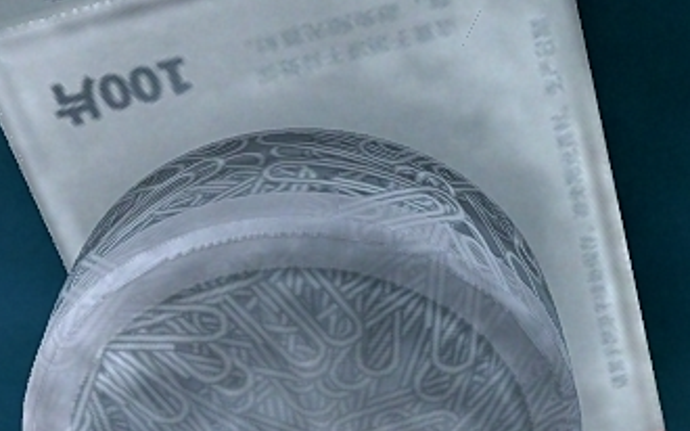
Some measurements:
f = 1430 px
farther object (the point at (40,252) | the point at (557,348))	The point at (40,252)
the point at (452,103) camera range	160 mm
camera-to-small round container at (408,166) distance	157 mm
